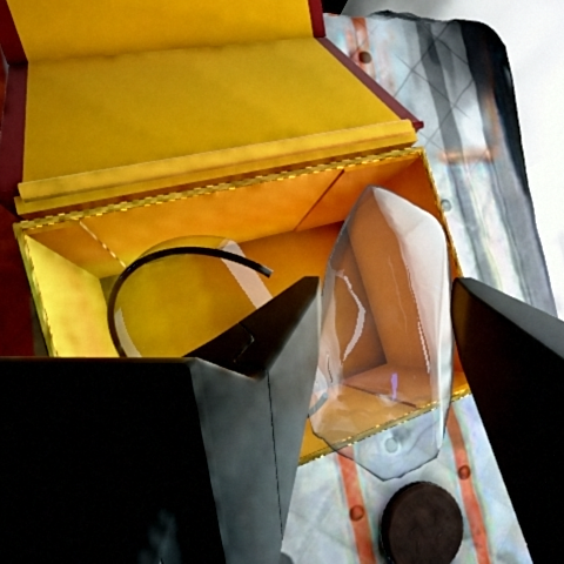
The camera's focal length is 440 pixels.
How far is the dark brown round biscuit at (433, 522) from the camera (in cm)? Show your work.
Actual span ≈ 4.7 cm
Edges: (380, 522), (463, 522)
Apparent span = 463 - 380 = 83 px
Depth = focal length × actual span / apparent span = 440 × 4.7 / 83 = 24.9 cm
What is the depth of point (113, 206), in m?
0.130
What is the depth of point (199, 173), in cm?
13.8
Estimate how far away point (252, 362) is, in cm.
6.3
